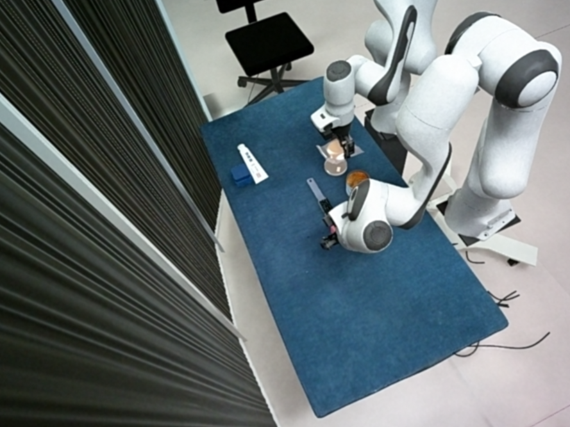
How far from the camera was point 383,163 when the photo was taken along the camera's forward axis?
1.361 m

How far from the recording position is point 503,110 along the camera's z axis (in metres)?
0.762

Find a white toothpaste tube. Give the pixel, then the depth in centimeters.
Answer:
(247, 155), 143.3 centimeters

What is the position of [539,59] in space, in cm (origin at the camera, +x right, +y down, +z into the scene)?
(41.0, -24.8, 57.7)

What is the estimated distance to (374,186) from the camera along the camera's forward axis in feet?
2.838

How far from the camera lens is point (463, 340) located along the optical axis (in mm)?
1020

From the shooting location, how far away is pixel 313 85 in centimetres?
162.3

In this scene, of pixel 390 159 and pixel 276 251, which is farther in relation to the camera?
pixel 390 159

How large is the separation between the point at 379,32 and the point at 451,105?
633 mm

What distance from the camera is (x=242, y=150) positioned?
144.4 cm

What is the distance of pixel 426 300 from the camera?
1089mm

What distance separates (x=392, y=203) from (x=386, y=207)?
0.016 m

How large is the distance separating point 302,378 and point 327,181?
2.186ft

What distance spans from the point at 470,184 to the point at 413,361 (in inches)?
20.28

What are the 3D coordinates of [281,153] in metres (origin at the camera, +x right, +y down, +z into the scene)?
(-0.012, -0.233, 1.448)

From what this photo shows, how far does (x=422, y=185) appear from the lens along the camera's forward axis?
0.828 m

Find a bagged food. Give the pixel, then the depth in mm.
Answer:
[327,150], 1267 mm

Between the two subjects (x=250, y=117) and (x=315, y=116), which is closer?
(x=315, y=116)

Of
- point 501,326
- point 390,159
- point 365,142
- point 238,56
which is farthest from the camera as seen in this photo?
point 238,56

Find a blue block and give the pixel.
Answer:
[241, 179]
